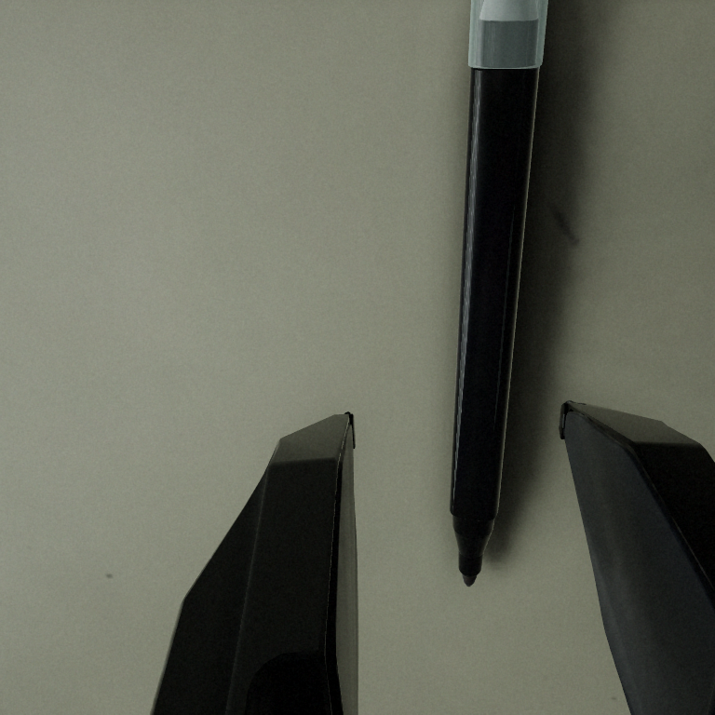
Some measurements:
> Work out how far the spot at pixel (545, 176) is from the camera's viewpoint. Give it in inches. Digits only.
4.6
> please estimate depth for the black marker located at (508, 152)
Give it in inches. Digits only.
4.2
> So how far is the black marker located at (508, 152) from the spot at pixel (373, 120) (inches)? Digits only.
1.0
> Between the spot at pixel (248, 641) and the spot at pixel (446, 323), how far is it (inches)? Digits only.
3.4
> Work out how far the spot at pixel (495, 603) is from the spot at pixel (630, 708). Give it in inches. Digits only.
3.6
